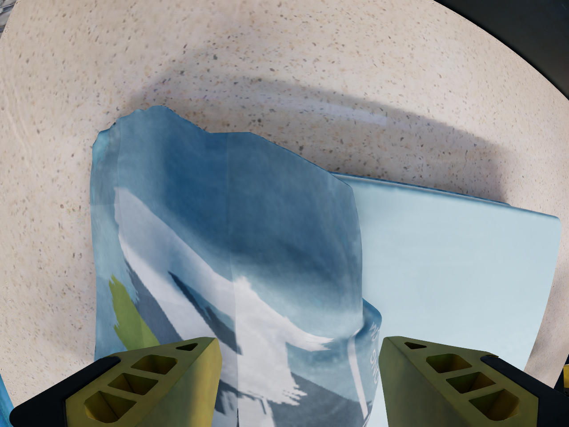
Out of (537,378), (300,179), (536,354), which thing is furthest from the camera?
(537,378)

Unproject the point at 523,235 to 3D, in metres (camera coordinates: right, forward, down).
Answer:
(0.185, 0.163, 0.017)

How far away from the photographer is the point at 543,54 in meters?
0.234

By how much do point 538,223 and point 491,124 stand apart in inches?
5.45

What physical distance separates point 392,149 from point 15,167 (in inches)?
12.66

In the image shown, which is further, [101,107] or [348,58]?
[348,58]

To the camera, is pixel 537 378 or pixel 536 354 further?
pixel 537 378

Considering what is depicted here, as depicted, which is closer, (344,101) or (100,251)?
(100,251)

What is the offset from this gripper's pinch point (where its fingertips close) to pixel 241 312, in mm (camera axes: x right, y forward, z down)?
(-22, 8, -11)

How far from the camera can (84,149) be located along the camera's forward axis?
6.73 inches

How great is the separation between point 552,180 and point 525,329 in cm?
26.9

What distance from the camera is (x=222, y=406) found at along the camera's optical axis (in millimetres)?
96

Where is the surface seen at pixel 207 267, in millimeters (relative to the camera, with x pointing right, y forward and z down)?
(-29, 102, 20)

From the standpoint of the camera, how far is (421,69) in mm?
224

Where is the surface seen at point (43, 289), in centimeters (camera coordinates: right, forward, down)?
(-20.1, 17.0, 6.4)

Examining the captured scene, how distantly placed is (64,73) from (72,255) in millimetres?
148

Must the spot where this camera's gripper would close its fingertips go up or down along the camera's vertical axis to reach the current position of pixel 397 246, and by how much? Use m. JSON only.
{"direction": "up", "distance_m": 0.030}

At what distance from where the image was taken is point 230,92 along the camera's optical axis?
191mm

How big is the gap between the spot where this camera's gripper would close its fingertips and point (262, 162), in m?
0.066

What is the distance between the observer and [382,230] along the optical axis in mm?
133

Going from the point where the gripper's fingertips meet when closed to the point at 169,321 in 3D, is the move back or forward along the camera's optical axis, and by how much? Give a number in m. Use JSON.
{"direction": "forward", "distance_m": 0.023}

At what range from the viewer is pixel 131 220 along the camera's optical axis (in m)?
0.116

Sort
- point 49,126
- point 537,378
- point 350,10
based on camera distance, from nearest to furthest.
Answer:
point 49,126
point 350,10
point 537,378

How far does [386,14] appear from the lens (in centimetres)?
21.2

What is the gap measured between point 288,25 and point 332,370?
236 millimetres

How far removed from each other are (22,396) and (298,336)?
0.334 m

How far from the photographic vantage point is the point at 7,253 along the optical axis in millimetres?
159
